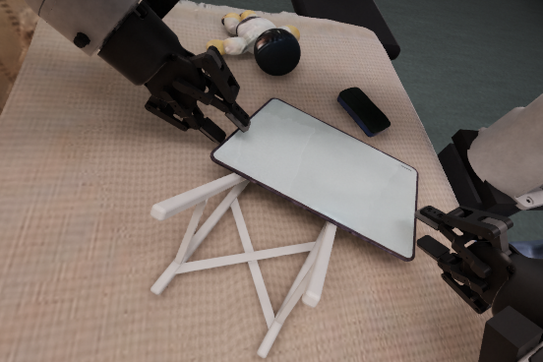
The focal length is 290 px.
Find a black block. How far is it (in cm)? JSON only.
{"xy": [370, 114], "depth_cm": 53.9}
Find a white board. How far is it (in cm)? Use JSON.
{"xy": [287, 146], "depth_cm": 43.9}
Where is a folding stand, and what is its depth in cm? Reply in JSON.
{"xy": [315, 273], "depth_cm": 24.5}
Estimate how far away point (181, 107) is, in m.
0.363
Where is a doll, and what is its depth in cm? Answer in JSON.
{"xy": [270, 45], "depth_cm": 50.1}
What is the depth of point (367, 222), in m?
0.382
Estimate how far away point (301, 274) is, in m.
0.370
